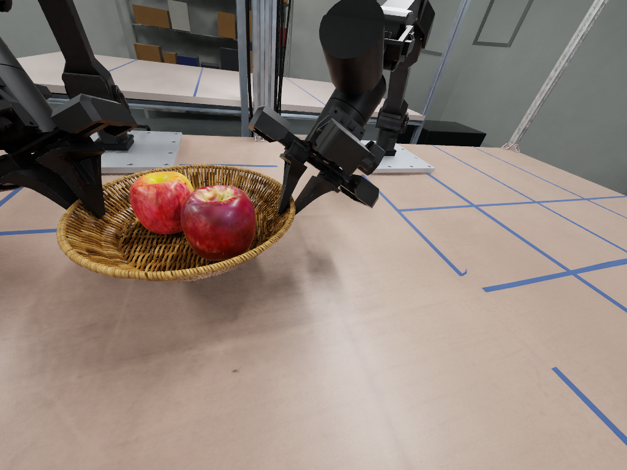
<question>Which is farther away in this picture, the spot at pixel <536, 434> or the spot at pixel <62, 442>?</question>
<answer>spot at pixel <536, 434></answer>
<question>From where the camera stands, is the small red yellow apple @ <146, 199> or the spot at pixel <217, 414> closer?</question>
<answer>spot at pixel <217, 414></answer>
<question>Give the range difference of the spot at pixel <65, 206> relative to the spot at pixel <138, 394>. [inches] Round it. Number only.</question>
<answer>2</answer>
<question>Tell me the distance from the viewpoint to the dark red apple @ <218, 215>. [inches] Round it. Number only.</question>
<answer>9</answer>
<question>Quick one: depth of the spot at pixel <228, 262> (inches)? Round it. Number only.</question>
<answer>9</answer>
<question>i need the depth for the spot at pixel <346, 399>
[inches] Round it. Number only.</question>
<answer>10</answer>
